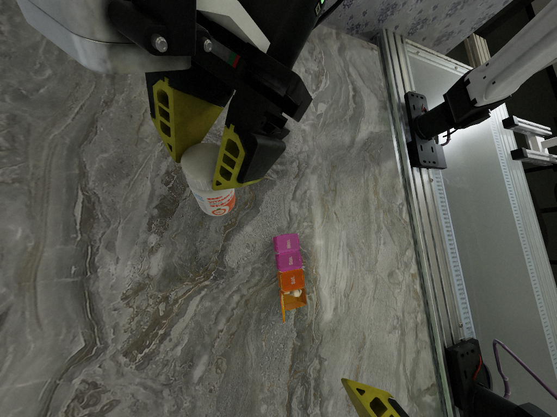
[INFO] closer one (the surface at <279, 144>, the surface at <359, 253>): surface at <279, 144>
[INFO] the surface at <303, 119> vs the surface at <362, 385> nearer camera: surface at <362, 385>
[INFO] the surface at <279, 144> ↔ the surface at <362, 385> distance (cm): 22.4
